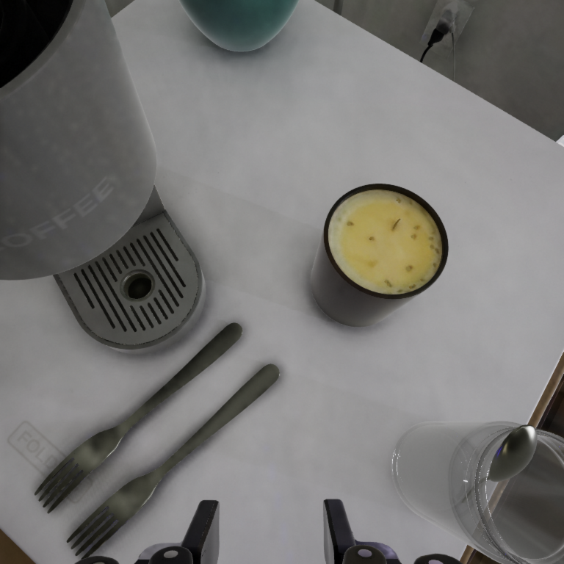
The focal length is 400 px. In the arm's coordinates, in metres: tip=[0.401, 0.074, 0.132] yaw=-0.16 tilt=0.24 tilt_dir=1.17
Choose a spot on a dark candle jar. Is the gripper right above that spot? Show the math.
Dark candle jar: at (363, 284)
Where the gripper would land: (263, 471)
Offset right in the picture ≈ 0.063 m
Offset up in the picture ≈ 0.128 m
Picture right, in the arm's axes = (cos(yaw), sin(yaw)) = (cos(-0.16), sin(-0.16)) = (0.987, -0.159)
Picture up, in the arm's axes = (-sin(yaw), cos(yaw)) = (0.159, 0.987)
Move = offset right × picture right + offset up × picture up = 0.063 × (0.987, -0.159) + 0.128 × (0.159, 0.987) = (0.083, 0.116) m
New position = tip + move = (0.401, 0.074) + (0.083, 0.116) = (0.484, 0.190) m
Distance to move = √(0.083² + 0.116²) = 0.143 m
Lined up (within 0.02 m)? 0.143 ≥ 0.02, so no
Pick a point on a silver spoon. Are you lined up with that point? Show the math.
Silver spoon: at (520, 450)
Where the gripper would land: (263, 471)
Offset right in the picture ≈ 0.125 m
Offset up in the picture ≈ 0.025 m
Picture right, in the arm's axes = (cos(yaw), sin(yaw)) = (cos(-0.16), sin(-0.16)) = (0.987, -0.159)
Picture up, in the arm's axes = (-sin(yaw), cos(yaw)) = (0.159, 0.987)
Move = offset right × picture right + offset up × picture up = 0.125 × (0.987, -0.159) + 0.025 × (0.159, 0.987) = (0.127, 0.005) m
New position = tip + move = (0.401, 0.074) + (0.127, 0.005) = (0.528, 0.079) m
Distance to move = √(0.127² + 0.005²) = 0.127 m
Lined up (within 0.02 m)? 0.127 ≥ 0.02, so no
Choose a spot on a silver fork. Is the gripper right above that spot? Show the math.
Silver fork: at (134, 496)
Where the gripper would land: (263, 471)
Offset right in the picture ≈ -0.096 m
Offset up in the picture ≈ -0.014 m
Picture right, in the arm's axes = (cos(yaw), sin(yaw)) = (cos(-0.16), sin(-0.16)) = (0.987, -0.159)
Picture up, in the arm's axes = (-sin(yaw), cos(yaw)) = (0.159, 0.987)
Move = offset right × picture right + offset up × picture up = -0.096 × (0.987, -0.159) + (-0.014) × (0.159, 0.987) = (-0.097, 0.001) m
New position = tip + move = (0.401, 0.074) + (-0.097, 0.001) = (0.304, 0.075) m
Distance to move = √((-0.097)² + 0.001²) = 0.097 m
Lined up (within 0.02 m)? 0.097 ≥ 0.02, so no
